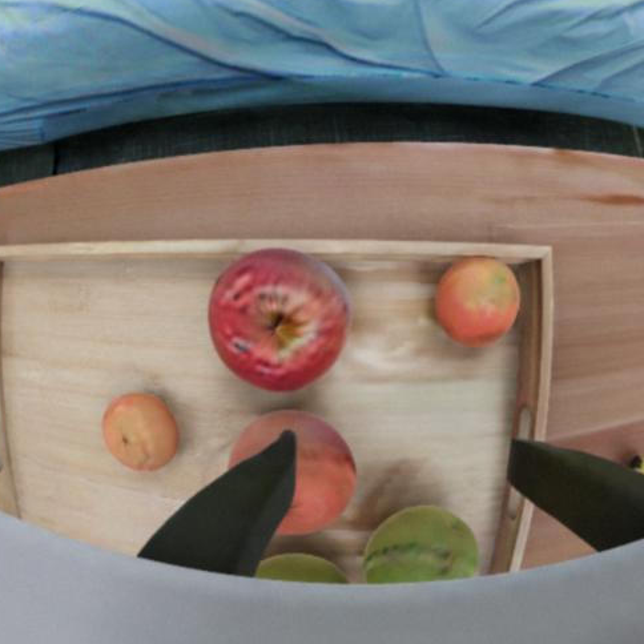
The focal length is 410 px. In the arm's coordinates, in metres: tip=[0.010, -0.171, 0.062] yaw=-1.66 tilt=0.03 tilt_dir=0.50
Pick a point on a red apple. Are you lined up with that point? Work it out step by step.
Red apple: at (265, 302)
Spot straight below the gripper: (373, 390)
Error right in the picture ≈ -0.061 m
Error up in the picture ≈ 0.053 m
Picture right, in the arm's axes = (cos(yaw), sin(yaw)) = (cos(-1.66), sin(-1.66)) = (-0.089, -0.996)
Picture up, in the arm's axes = (-sin(yaw), cos(yaw)) = (0.996, -0.089)
Move = error right · picture right + error up · picture up = -0.061 · (-0.089, -0.996) + 0.053 · (0.996, -0.089) = (0.058, 0.056) m
Target = tip + move = (0.010, -0.171) + (0.058, 0.056) = (0.068, -0.115) m
Length of the move = √(0.058² + 0.056²) = 0.081 m
Lined up (within 0.02 m)? 0.081 ≥ 0.02, so no
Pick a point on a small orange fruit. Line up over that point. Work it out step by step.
Small orange fruit: at (135, 418)
Spot straight below the gripper: (373, 390)
Error right in the picture ≈ -0.144 m
Error up in the picture ≈ -0.022 m
Picture right, in the arm's axes = (cos(yaw), sin(yaw)) = (cos(-1.66), sin(-1.66)) = (-0.089, -0.996)
Picture up, in the arm's axes = (-sin(yaw), cos(yaw)) = (0.996, -0.089)
Move = error right · picture right + error up · picture up = -0.144 · (-0.089, -0.996) + (-0.022) · (0.996, -0.089) = (-0.009, 0.145) m
Target = tip + move = (0.010, -0.171) + (-0.009, 0.145) = (0.001, -0.026) m
Length of the move = √((-0.009)² + 0.145²) = 0.145 m
Lined up before the move (within 0.02 m)? 0.145 ≥ 0.02, so no
